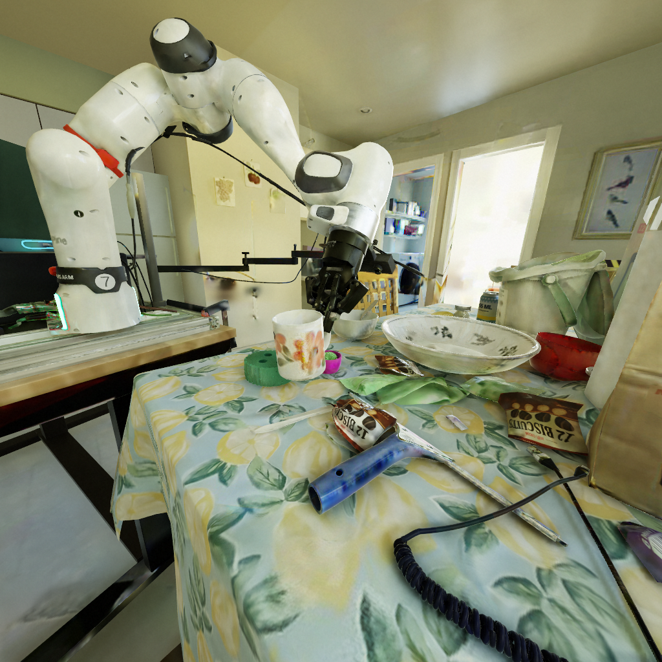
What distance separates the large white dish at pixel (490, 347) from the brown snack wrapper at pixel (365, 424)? Just about 487 mm.
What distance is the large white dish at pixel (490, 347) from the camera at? It's 668 mm away.
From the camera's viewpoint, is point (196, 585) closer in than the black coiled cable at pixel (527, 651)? No.
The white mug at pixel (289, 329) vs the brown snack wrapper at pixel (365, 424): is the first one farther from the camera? Yes.
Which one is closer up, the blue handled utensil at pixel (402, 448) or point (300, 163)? The blue handled utensil at pixel (402, 448), it seems.
